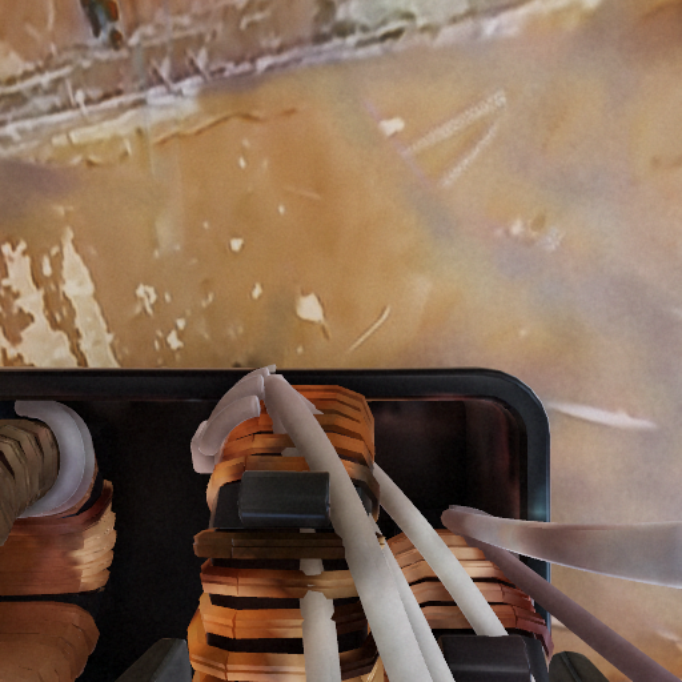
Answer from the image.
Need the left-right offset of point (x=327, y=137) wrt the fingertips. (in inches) left 0.8 in
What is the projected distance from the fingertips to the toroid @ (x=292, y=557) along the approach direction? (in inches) 0.9 in
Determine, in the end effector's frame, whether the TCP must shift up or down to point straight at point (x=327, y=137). up
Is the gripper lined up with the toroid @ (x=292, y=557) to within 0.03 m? yes
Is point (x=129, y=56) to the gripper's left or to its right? left
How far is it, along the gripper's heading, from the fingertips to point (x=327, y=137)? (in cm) 17.9 cm
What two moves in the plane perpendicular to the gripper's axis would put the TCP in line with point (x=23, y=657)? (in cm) left 11.5 cm / down 7.0 cm
